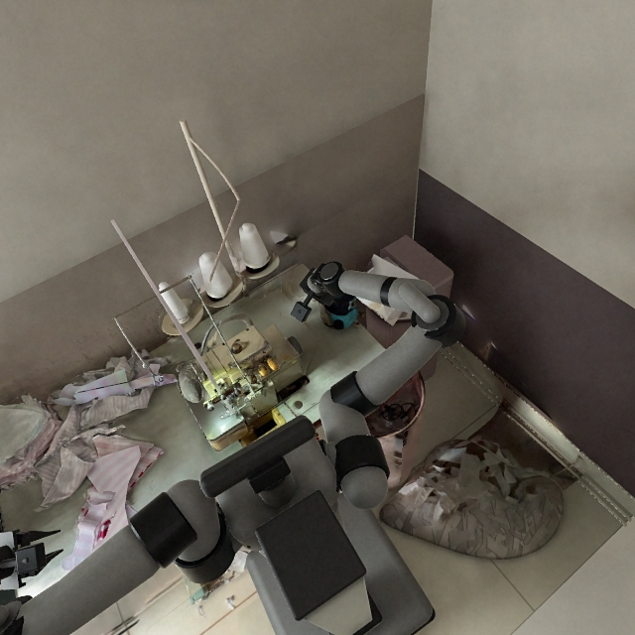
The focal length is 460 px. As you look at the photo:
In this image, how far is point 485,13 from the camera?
3.781 ft

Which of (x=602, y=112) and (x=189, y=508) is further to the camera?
(x=602, y=112)

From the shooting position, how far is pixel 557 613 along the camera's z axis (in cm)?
153.5

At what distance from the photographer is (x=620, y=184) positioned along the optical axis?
1088mm

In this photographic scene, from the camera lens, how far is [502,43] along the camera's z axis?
1156mm

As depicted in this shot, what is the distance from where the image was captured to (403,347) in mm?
855

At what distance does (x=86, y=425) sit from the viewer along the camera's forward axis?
1300 mm

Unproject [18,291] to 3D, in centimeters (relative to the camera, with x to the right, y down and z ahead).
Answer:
(-73.2, -6.4, 111.5)

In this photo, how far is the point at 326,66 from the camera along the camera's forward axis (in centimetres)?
120.9

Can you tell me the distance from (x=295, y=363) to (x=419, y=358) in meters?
0.478

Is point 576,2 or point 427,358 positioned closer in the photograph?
point 427,358

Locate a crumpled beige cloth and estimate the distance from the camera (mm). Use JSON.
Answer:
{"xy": [71, 464], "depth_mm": 1224}

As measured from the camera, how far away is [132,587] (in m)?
0.623

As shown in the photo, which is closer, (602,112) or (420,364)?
(420,364)

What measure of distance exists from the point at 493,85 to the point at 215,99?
29.44 inches

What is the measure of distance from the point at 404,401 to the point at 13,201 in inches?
48.88

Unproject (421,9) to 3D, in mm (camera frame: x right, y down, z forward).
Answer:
(288, -854, 1263)

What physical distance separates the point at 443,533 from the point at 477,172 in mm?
1267

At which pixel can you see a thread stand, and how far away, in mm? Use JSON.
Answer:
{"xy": [267, 268], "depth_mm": 1417}
